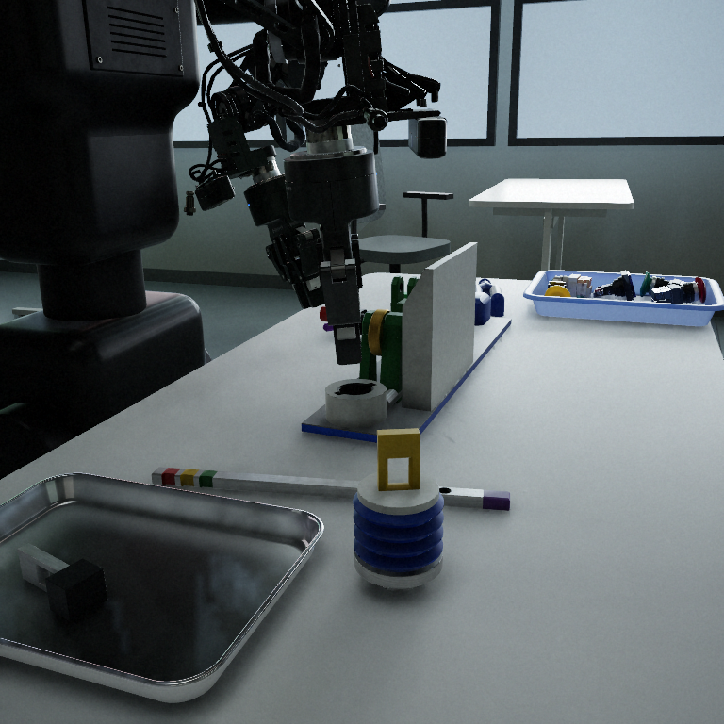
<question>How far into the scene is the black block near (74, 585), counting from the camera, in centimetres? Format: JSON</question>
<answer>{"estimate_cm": 42.7}</answer>
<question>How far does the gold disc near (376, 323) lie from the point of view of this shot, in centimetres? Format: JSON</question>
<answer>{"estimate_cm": 72.5}</answer>
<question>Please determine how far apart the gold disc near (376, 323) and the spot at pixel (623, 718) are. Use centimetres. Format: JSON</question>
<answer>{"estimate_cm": 44.0}</answer>
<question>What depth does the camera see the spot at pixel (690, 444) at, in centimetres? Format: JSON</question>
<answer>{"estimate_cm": 65.8}</answer>
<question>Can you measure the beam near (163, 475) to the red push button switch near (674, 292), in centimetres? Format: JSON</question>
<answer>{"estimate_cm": 85.3}</answer>
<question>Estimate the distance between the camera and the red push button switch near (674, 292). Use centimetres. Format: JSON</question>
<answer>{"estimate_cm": 112.3}</answer>
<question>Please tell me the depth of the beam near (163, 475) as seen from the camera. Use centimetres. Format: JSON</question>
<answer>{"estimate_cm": 59.5}</answer>
